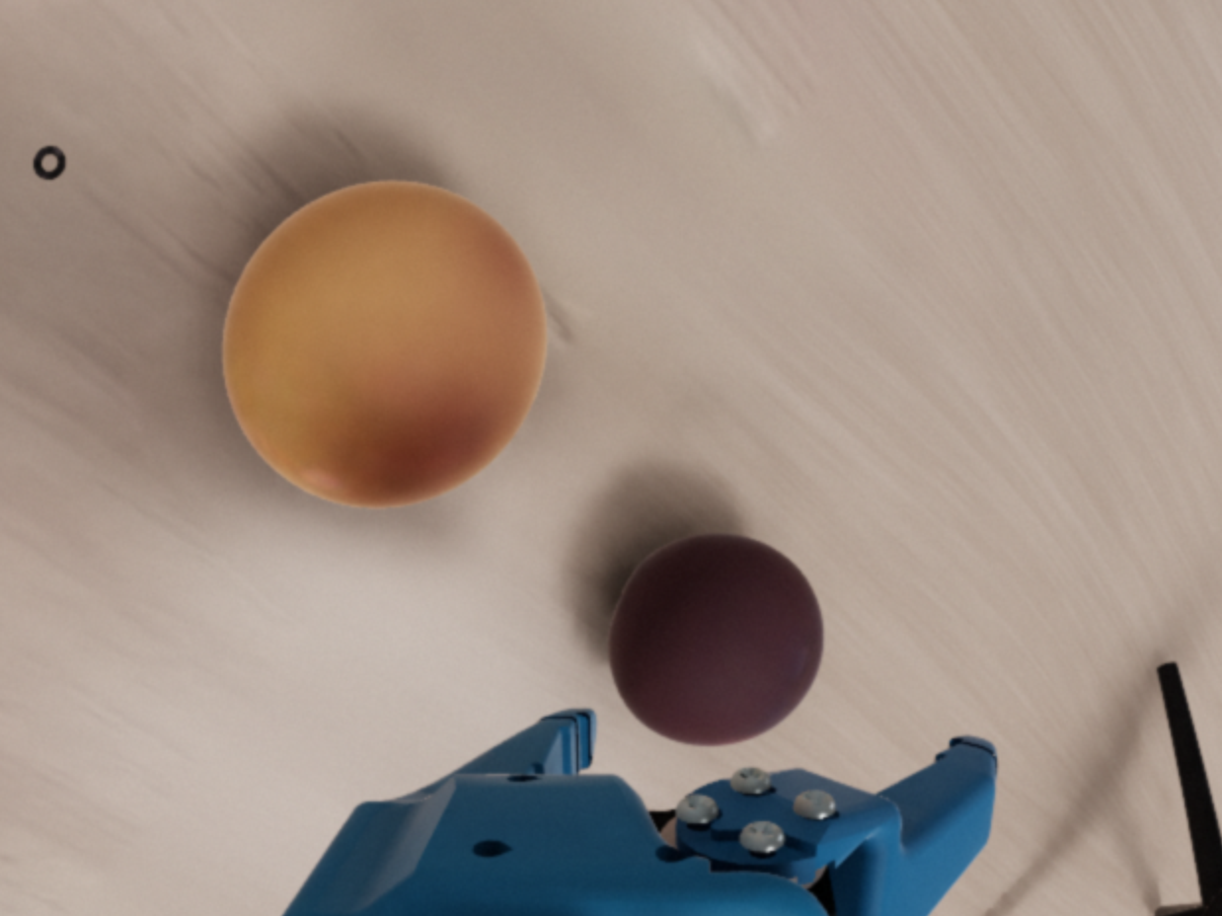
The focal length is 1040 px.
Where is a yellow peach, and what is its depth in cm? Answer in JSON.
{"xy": [370, 368], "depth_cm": 16.6}
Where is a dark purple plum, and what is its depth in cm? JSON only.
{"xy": [719, 652], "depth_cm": 22.6}
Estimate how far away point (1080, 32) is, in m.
0.31
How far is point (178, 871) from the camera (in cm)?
21.8
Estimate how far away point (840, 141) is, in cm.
27.3
